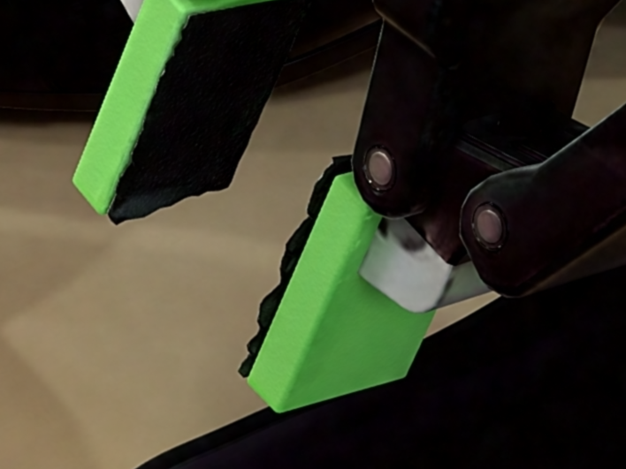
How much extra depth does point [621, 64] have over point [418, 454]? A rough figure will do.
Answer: 7 in
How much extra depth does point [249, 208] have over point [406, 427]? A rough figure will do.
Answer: 6 in
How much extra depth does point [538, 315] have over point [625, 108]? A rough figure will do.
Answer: 4 in
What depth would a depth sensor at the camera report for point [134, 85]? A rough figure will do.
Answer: 19 in
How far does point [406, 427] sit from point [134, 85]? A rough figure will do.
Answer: 3 in
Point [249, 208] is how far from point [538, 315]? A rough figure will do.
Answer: 7 in
